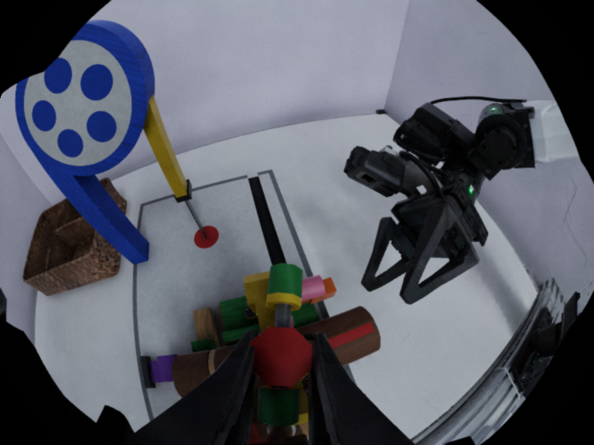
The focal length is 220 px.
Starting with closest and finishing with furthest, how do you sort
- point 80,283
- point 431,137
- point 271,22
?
point 431,137
point 80,283
point 271,22

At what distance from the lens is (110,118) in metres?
0.103

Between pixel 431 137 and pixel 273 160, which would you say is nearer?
pixel 431 137

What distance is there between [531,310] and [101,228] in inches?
30.59

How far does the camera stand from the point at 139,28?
9.25 inches

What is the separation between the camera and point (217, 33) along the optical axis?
1.062 feet

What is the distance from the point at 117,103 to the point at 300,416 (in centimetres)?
21.8

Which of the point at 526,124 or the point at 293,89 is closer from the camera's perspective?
the point at 526,124

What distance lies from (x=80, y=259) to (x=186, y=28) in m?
0.470

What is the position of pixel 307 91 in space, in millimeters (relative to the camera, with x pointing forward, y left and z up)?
(531, -28, 356)

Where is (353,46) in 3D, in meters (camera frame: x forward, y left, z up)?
(0.454, -0.151, 0.475)

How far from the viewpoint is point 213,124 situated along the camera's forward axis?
49.9 centimetres

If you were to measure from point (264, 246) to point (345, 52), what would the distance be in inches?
21.75

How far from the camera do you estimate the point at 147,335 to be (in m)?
0.187

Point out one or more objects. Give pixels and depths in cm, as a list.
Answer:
- green cylinder [286, 409]: 6.4 cm
- purple angular block [162, 372]: 13.4 cm

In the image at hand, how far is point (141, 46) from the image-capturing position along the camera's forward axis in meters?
0.090

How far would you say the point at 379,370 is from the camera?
0.238 metres

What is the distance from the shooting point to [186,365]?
0.132m
